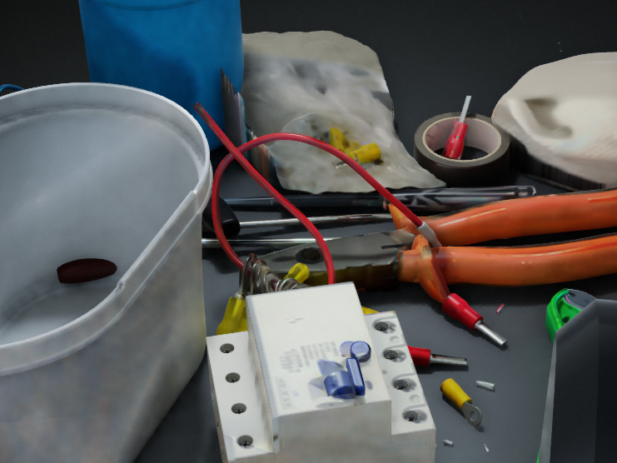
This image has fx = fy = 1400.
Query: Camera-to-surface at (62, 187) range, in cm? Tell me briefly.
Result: Approximately 68.8 cm.
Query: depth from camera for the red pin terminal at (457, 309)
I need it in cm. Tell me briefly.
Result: I'd say 68.4 cm.
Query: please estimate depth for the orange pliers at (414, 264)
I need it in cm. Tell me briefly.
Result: Approximately 69.6 cm.
